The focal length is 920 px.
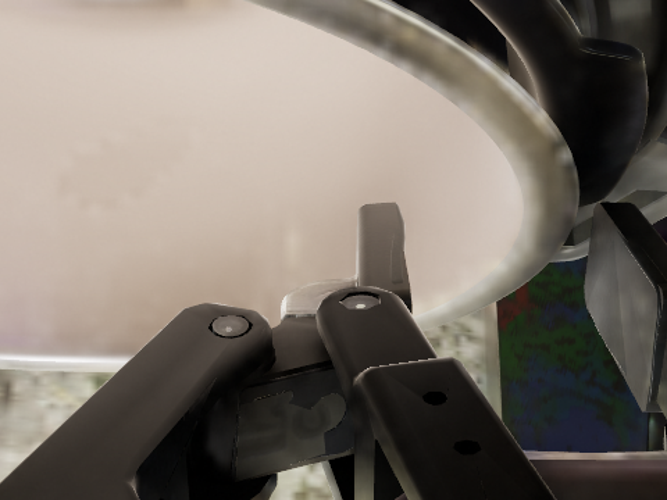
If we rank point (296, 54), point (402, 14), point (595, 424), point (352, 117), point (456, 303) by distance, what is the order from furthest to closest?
point (595, 424) > point (296, 54) > point (352, 117) > point (456, 303) > point (402, 14)

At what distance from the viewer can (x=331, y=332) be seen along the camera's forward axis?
0.390ft

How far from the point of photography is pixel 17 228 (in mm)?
261

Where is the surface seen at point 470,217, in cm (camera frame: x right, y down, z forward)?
(2.9, -0.7, 19.6)

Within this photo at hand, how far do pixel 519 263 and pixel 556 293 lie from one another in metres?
0.17

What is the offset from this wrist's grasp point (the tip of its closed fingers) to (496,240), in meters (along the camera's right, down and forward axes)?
(0.002, -0.001, 0.007)

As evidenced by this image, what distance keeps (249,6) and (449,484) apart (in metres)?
0.22

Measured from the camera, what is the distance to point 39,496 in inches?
3.58

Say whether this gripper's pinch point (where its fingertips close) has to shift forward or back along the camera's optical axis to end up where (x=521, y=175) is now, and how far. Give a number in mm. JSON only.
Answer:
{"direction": "back", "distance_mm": 33}

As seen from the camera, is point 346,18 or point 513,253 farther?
point 513,253

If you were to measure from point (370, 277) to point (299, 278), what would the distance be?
11.0 cm

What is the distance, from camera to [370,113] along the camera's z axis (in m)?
0.24

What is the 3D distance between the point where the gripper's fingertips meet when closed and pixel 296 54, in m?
0.12

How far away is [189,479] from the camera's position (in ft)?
0.42

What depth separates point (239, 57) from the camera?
28.0 cm

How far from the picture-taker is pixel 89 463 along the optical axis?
96 mm

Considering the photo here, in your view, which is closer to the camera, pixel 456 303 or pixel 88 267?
pixel 456 303

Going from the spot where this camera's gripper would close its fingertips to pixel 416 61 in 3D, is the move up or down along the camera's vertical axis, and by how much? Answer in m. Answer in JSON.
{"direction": "up", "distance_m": 0.021}

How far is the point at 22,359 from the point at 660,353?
17.5 cm

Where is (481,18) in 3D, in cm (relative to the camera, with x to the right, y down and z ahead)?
(2.2, -3.4, 13.7)

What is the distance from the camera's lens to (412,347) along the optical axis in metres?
0.12

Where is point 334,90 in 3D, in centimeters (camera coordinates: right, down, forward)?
(0.0, -4.4, 25.7)

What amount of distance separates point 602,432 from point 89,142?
18.9 centimetres

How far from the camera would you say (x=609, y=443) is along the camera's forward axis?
0.989 feet

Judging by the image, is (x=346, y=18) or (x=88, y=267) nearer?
(x=346, y=18)

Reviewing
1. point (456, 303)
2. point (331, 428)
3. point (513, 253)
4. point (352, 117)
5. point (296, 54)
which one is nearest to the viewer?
point (331, 428)

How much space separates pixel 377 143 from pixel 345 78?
0.03 meters
